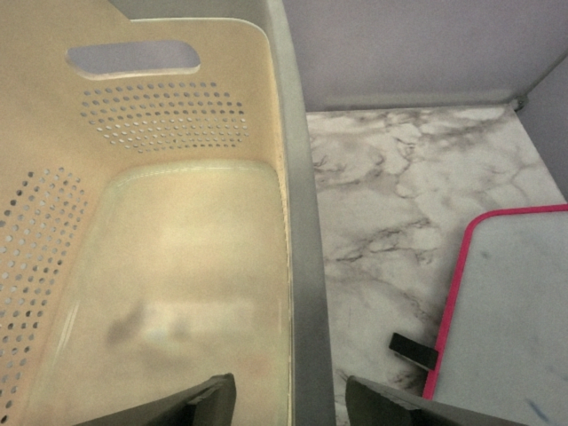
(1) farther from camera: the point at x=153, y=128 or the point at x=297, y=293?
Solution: the point at x=153, y=128
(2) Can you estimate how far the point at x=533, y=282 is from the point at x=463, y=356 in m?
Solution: 0.079 metres
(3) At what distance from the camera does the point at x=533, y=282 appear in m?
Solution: 0.175 metres
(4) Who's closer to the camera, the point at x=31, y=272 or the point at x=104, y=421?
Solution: the point at x=104, y=421
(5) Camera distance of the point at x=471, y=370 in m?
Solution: 0.171 metres
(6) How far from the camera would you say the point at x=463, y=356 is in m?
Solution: 0.180 metres
